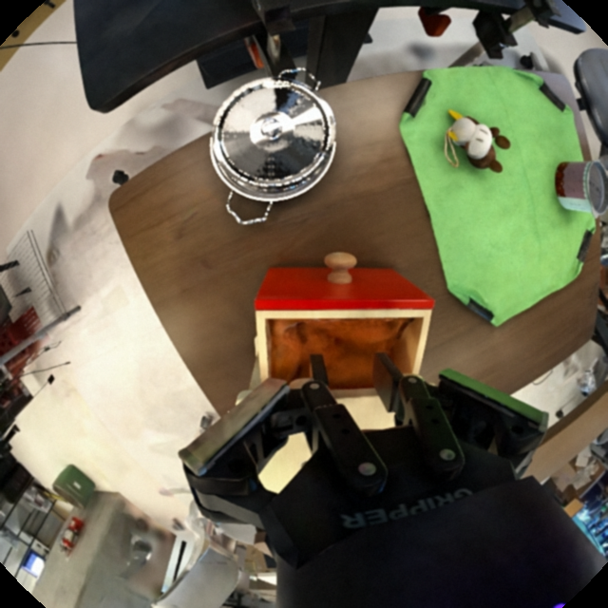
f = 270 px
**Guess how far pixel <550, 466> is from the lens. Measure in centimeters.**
22.5

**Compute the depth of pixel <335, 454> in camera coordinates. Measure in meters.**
0.073

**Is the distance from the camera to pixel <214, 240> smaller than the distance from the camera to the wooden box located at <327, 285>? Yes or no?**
No

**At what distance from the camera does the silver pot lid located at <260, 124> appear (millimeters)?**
172

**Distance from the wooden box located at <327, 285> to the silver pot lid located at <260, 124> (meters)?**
0.130

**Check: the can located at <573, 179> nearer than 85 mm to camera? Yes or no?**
No

